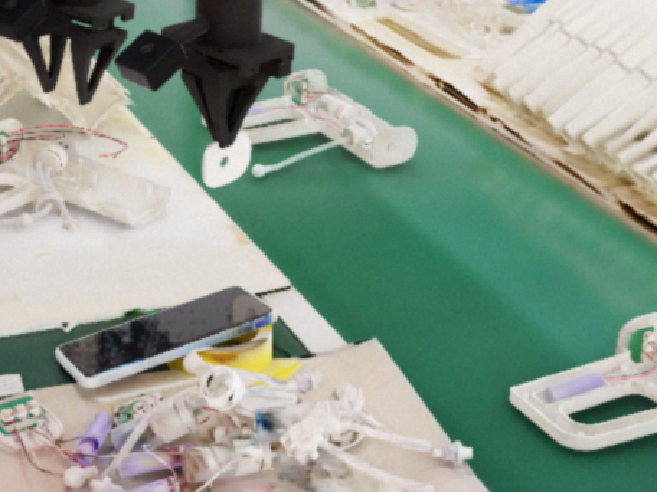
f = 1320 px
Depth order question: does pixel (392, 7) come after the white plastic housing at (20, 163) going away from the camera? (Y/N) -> Y.
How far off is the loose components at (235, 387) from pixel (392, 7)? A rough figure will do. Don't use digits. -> Four feet.
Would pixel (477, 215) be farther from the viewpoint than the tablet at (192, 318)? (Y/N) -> Y.
